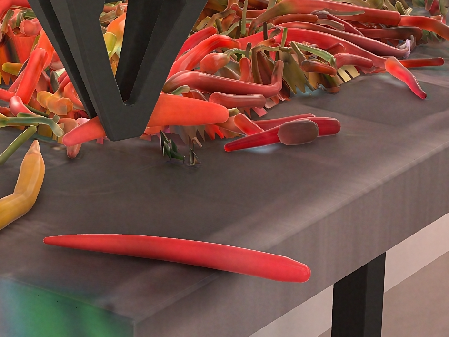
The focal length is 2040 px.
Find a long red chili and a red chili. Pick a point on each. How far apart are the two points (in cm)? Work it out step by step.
Long red chili: at (299, 273), depth ~ 74.2 cm
Red chili: at (199, 112), depth ~ 80.1 cm
Offset across the image ~ 7.2 cm
Depth offset = 80.1 - 74.2 = 5.9 cm
Distance = sqrt(offset across the image**2 + depth offset**2) = sqrt(7.2**2 + 5.9**2) = 9.3 cm
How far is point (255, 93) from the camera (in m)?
0.920
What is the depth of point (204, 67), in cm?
92.0
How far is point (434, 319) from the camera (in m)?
2.399
